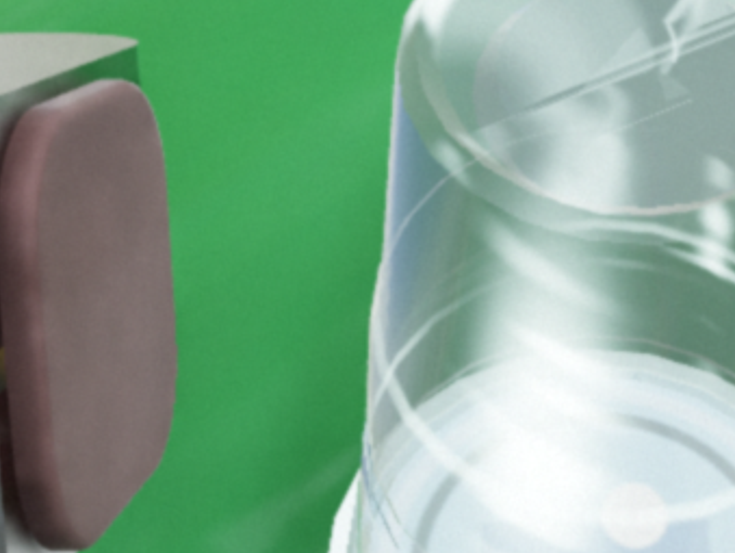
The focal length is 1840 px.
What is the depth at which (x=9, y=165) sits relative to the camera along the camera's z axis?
11.6cm

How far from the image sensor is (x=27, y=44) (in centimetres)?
14.6

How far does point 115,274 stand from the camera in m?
0.131

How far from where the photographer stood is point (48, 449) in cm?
11.8

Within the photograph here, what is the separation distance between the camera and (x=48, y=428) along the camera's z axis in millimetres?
117

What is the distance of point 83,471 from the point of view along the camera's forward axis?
12.4 cm

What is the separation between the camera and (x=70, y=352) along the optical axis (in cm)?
12.1

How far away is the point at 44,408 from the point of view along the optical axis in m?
0.117

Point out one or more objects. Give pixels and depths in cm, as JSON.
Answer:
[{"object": "clear water cup", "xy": [666, 298], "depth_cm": 13.4}]
